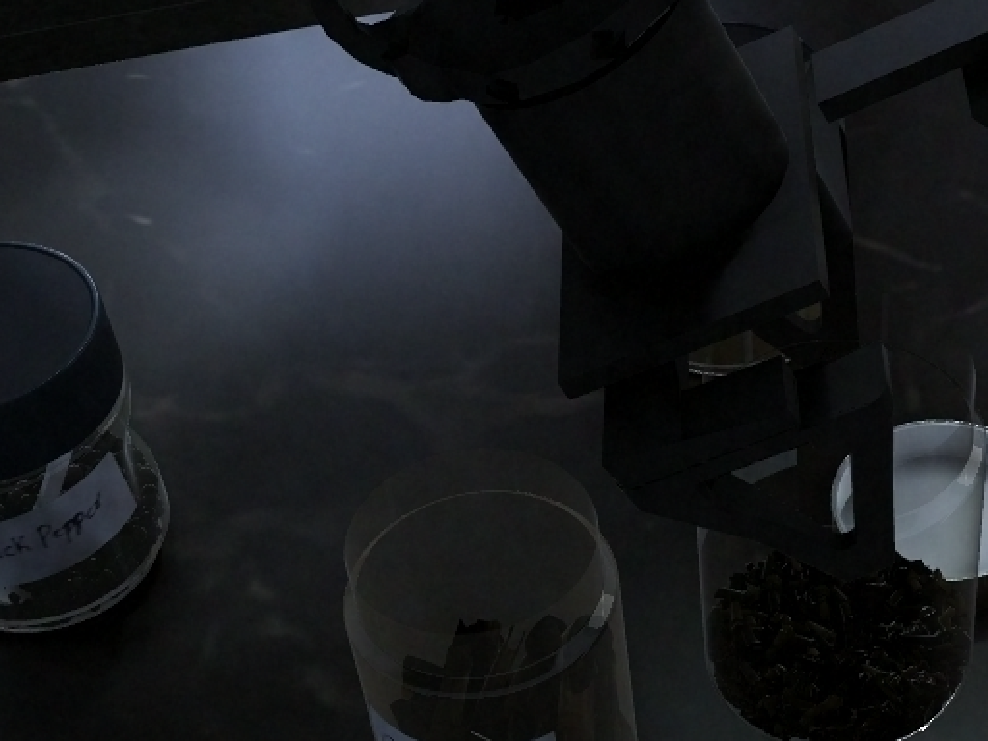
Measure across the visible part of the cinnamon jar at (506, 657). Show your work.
Real size ~ 7.7 cm
Endpoints: (362, 693), (624, 628)
Size in pixels = sqrt((624 - 362)**2 + (693 - 628)**2) = 270 px
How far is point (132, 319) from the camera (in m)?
0.828
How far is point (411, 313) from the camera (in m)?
0.828
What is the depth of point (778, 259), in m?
0.469
